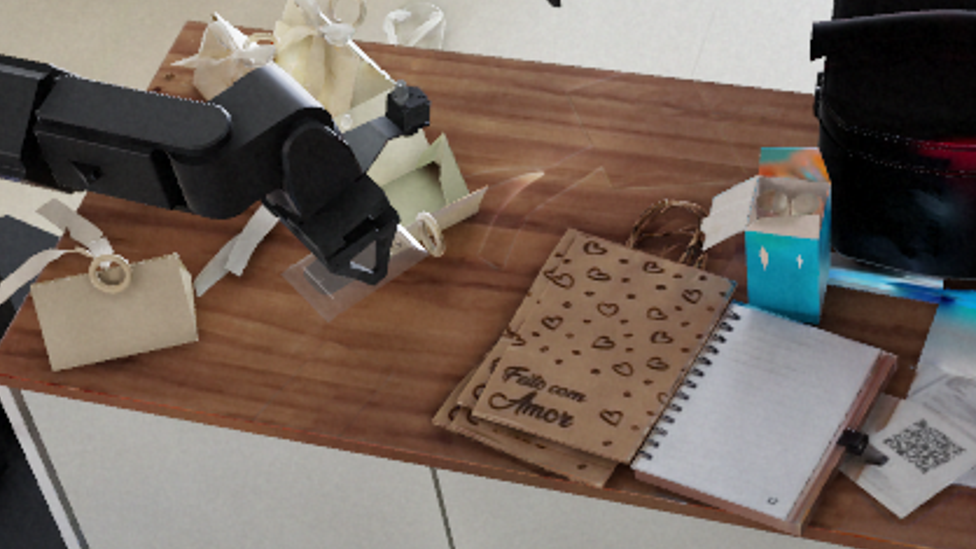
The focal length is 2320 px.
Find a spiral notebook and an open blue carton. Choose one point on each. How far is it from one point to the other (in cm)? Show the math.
Spiral notebook: pixel (750, 393), depth ≈ 177.8 cm
Open blue carton: pixel (790, 293), depth ≈ 181.0 cm
Difference across the image ≈ 8.5 cm
Depth difference = 181.0 - 177.8 = 3.2 cm
Distance = sqrt(difference across the image^2 + depth difference^2) = sqrt(8.5^2 + 3.2^2) = 9.1 cm
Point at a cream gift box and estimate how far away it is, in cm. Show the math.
Pixel: (150, 293)
Edge pixels: (39, 321), (191, 289)
Size in the image = sqrt((191 - 39)^2 + (321 - 289)^2) = 155 px
Physical size ≈ 12.9 cm
Distance from the camera = focal length * physical size / size in the image = 2320 * 12.9 / 155 = 193.1 cm
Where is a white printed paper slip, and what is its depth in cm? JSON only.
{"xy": [911, 463], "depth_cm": 171.9}
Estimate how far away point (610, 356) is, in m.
1.826
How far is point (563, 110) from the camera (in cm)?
205.1
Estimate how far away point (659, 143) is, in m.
2.001
